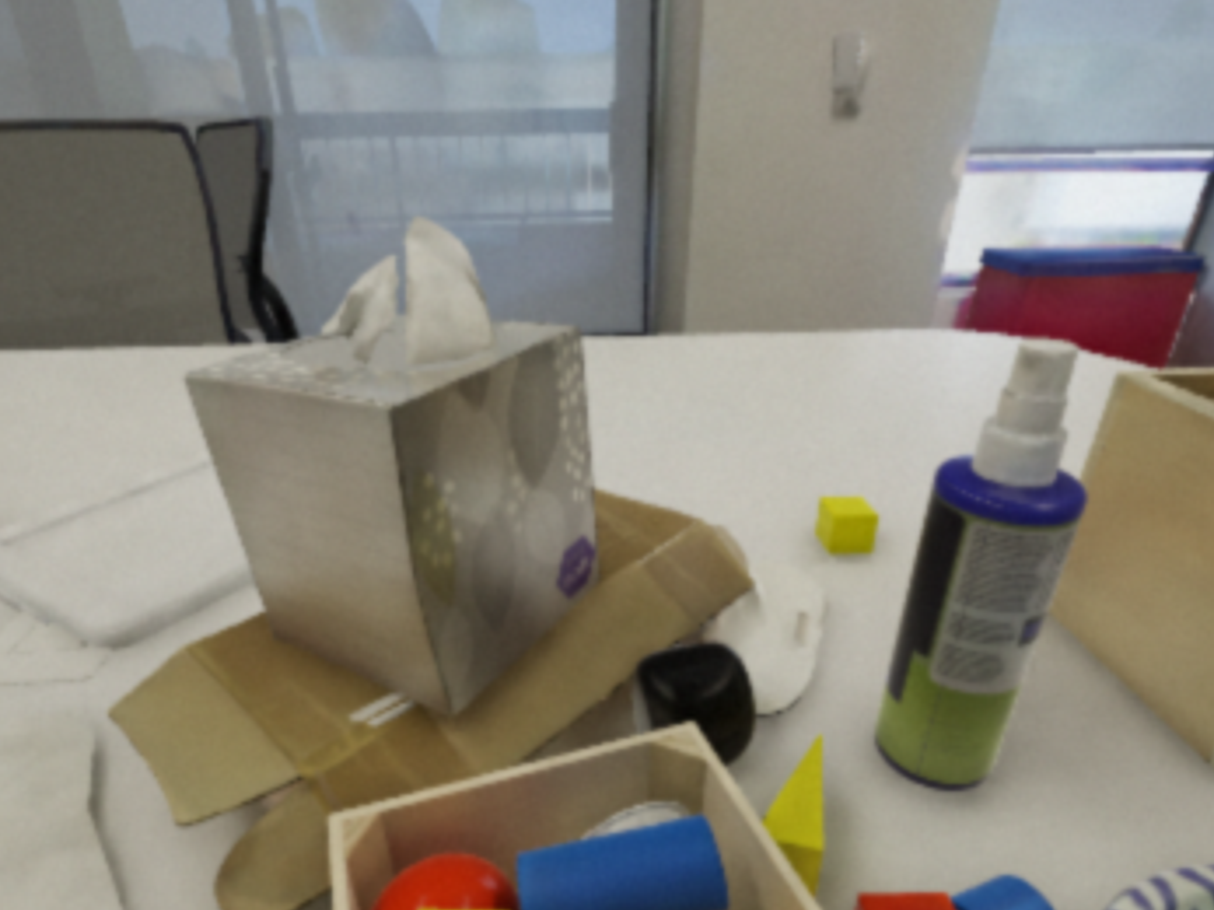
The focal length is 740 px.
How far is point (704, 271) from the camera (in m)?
2.00
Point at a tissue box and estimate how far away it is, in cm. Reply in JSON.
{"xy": [463, 467], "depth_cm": 26.8}
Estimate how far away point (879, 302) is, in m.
2.07
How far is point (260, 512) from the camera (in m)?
0.30
